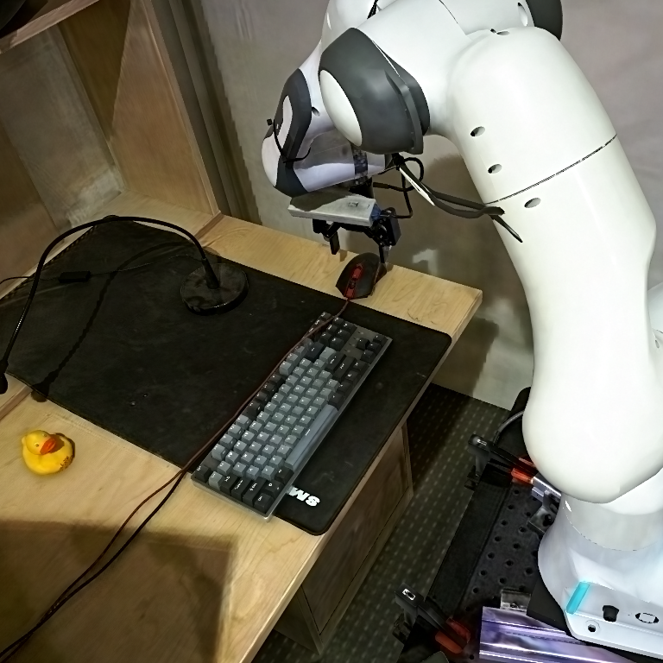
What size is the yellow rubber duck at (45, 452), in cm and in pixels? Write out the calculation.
Real size ≈ 7.3 cm
Endpoints: (22, 452), (72, 452)
Size in pixels = 72 − 22 = 50 px
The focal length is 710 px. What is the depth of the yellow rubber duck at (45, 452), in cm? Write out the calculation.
Depth = focal length × real size ÷ size in pixels = 710 × 7.3 ÷ 50 = 103.7 cm
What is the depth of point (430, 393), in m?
2.070
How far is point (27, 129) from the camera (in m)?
1.352
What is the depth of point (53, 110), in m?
1.387
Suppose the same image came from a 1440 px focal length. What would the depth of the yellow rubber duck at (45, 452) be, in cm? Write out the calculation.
Depth = focal length × real size ÷ size in pixels = 1440 × 7.3 ÷ 50 = 210.2 cm
